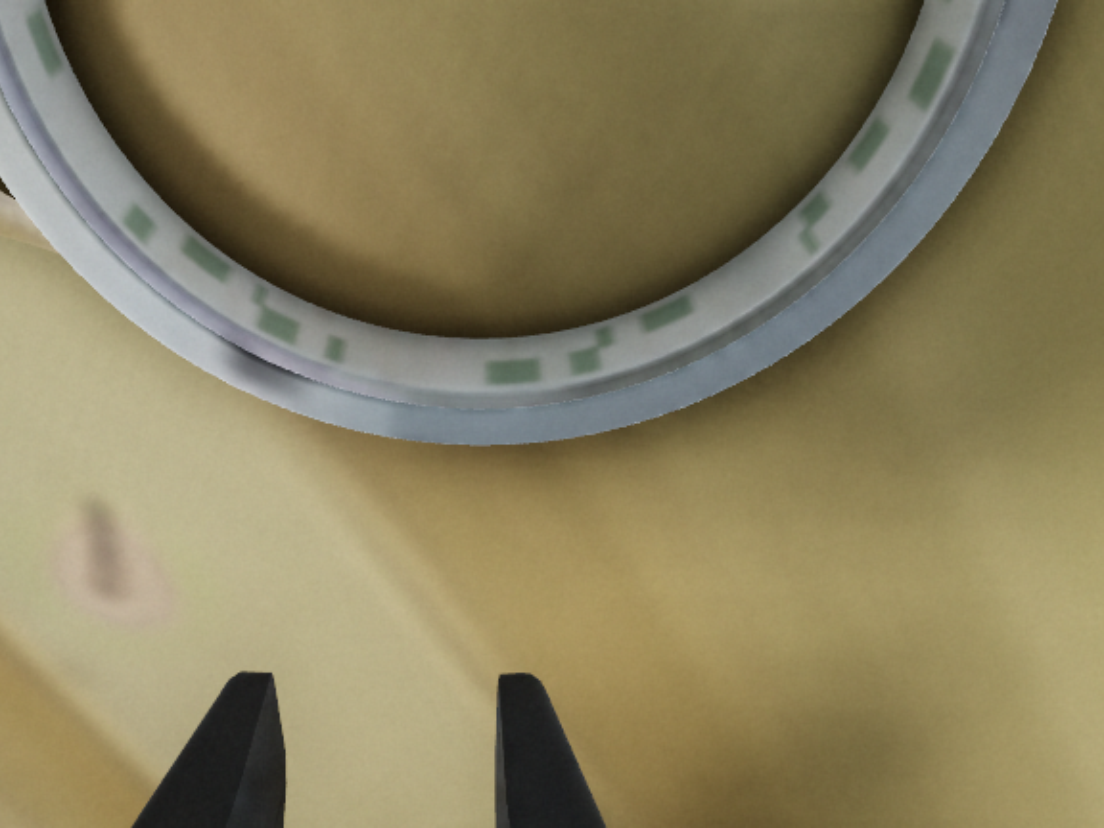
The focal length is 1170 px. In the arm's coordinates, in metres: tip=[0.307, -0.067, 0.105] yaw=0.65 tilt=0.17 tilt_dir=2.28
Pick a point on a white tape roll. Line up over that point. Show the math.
White tape roll: at (273, 349)
Going straight down, the gripper lands at: (408, 484)
Gap right in the image ≈ -0.012 m
Gap up in the image ≈ 0.023 m
Image right, in the arm's axes = (cos(yaw), sin(yaw)) = (cos(0.65), sin(0.65)) = (0.796, 0.605)
Image up, in the arm's axes = (-sin(yaw), cos(yaw)) = (-0.605, 0.796)
Move = gap right * image right + gap up * image up = -0.012 * (0.796, 0.605) + 0.023 * (-0.605, 0.796) = (-0.023, 0.011) m
Target = tip + move = (0.307, -0.067) + (-0.023, 0.011) = (0.284, -0.056) m
Distance to move = sqrt((-0.023)^2 + 0.011^2) = 0.025 m
Lined up before moving (within 0.02 m)? 0.025 >= 0.02, so no
